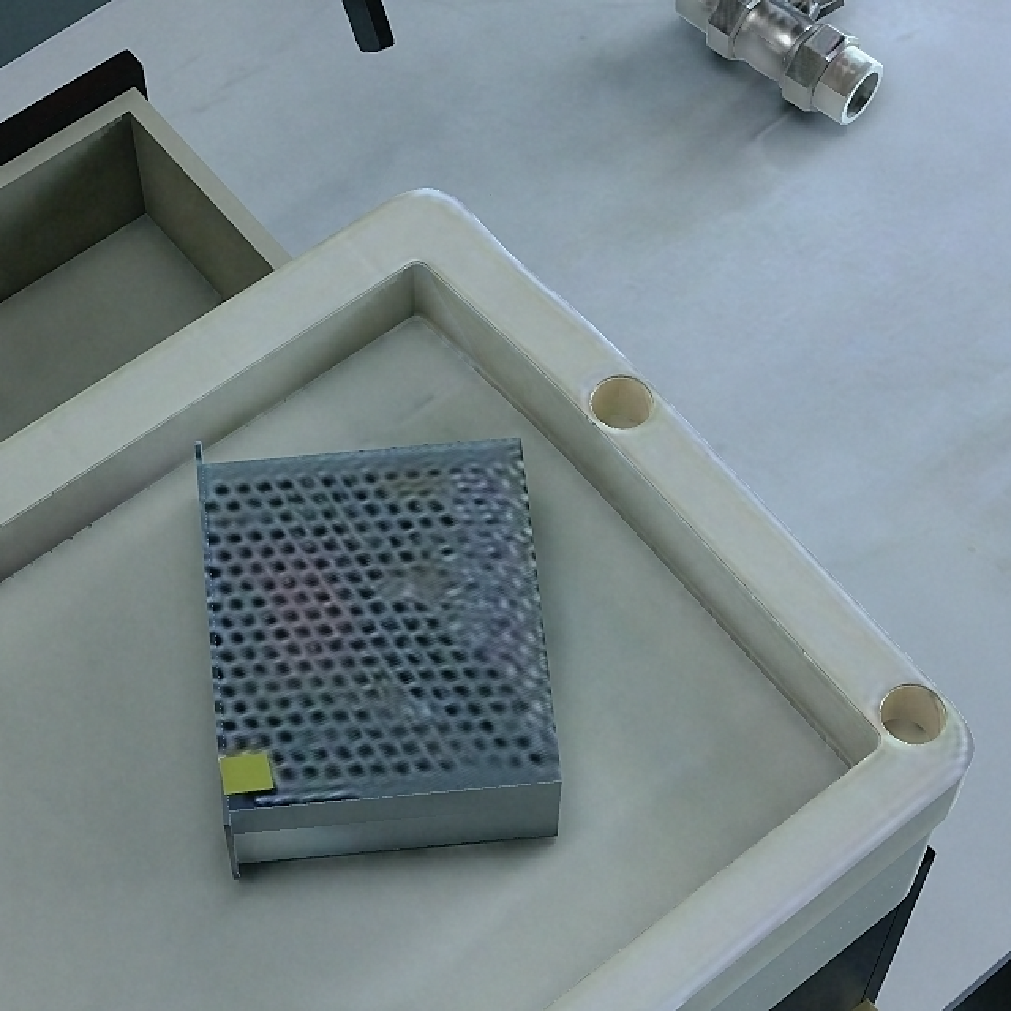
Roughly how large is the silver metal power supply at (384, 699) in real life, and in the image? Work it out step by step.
Real size: about 11.3 cm
Edge pixels: (366, 450), (396, 851)
Apparent size = sqrt((396 - 366)^2 + (851 - 450)^2) = 402 px
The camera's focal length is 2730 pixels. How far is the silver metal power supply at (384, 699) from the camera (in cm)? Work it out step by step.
Depth = focal length * real size / apparent size = 2730 * 11.3 / 402 = 76.7 cm
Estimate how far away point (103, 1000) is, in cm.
74.1
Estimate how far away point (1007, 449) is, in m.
1.165
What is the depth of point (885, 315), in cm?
119.8
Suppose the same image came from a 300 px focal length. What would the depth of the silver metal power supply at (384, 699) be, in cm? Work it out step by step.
Depth = focal length * real size / apparent size = 300 * 11.3 / 402 = 8.4 cm
